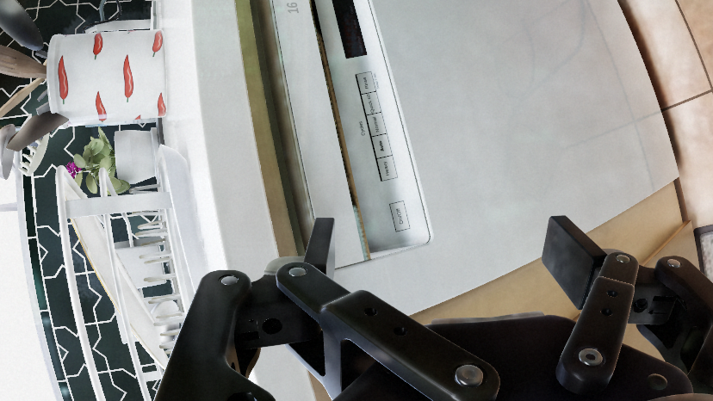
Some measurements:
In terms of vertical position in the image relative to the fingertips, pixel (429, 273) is further down.
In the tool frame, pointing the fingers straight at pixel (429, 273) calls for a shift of 2 cm right and 11 cm down.
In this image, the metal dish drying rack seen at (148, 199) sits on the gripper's left.
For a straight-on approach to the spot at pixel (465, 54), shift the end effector 8 cm right and 6 cm up.
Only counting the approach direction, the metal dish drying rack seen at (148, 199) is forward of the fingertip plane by 17 cm.
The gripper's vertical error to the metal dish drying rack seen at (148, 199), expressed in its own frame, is 6 cm down.
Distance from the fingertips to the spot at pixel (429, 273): 18 cm.
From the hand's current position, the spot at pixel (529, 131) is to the right.
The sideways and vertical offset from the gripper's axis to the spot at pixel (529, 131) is 16 cm right and 2 cm down.
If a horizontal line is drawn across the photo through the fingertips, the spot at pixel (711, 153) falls above it.
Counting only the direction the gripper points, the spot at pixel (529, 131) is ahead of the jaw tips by 29 cm.
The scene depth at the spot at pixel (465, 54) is 43 cm.
